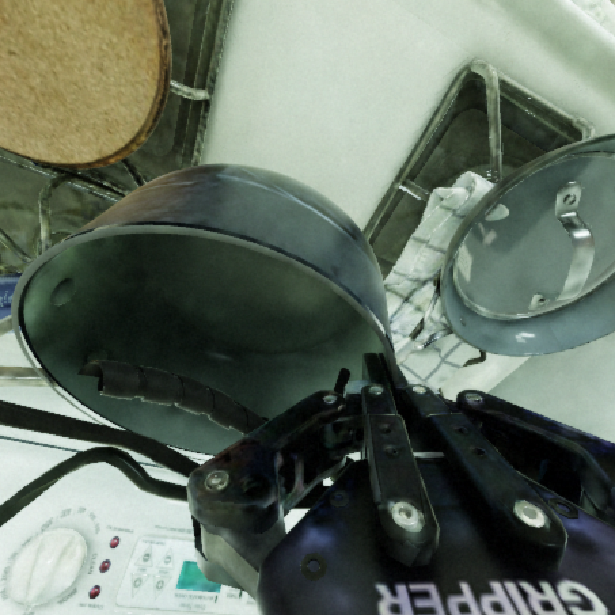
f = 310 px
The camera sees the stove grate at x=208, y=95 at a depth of 24.3 centimeters.
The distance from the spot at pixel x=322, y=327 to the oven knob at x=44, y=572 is 31.2 centimeters.
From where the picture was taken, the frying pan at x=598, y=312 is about 29.6 centimeters away.
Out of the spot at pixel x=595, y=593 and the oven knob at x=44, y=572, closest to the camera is the spot at pixel x=595, y=593.
